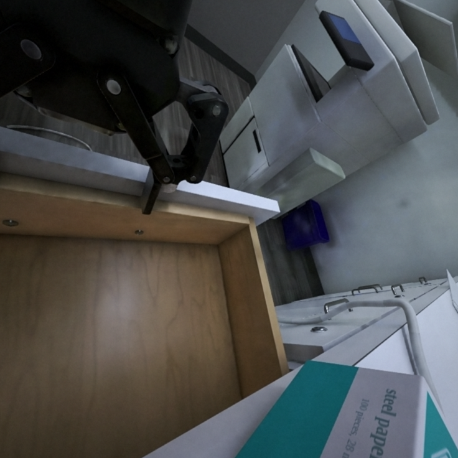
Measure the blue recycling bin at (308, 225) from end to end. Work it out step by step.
Real size ≈ 34.3 cm
Edges: (299, 207), (308, 246)
Size in pixels = sqrt((308 - 299)^2 + (246 - 207)^2) = 40 px
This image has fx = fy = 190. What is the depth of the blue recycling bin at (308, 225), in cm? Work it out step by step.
Depth = focal length * real size / size in pixels = 190 * 34.3 / 40 = 162.9 cm
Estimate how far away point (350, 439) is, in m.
0.068
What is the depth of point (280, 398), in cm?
9.9
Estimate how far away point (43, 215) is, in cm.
15.9
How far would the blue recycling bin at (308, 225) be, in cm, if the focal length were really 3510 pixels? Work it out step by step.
Depth = focal length * real size / size in pixels = 3510 * 34.3 / 40 = 3009.8 cm
